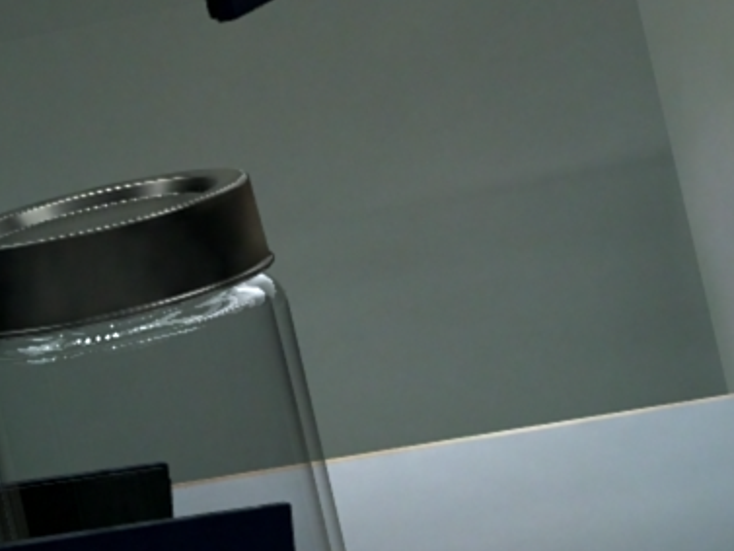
> Depth-wise, which is further back, the silver metal lid at [135, 275] or pixel [485, 477]? Format: JSON
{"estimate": "pixel [485, 477]"}
> The silver metal lid at [135, 275] to pixel [614, 540], how far? I need it in inches. Round it. Format: JSON
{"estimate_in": 6}
> Work out how far pixel [435, 450] is from the camera's viewpoint. I need it in inches. Round it. Format: JSON
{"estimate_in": 50}
> Compute the depth of pixel [372, 487] in camera coordinates. I need it in inches. Round it. Format: JSON
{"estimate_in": 49}
> closer one? pixel [579, 448] / pixel [257, 271]
Format: JSON
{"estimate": "pixel [257, 271]"}
> How far away from the viewer does pixel [614, 540] sit? I need it in inches. Round it. Format: JSON
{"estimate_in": 44}
> Please estimate how far pixel [637, 516] lies from pixel [435, 450]. I need it in inches. Round it. Format: JSON
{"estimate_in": 6}
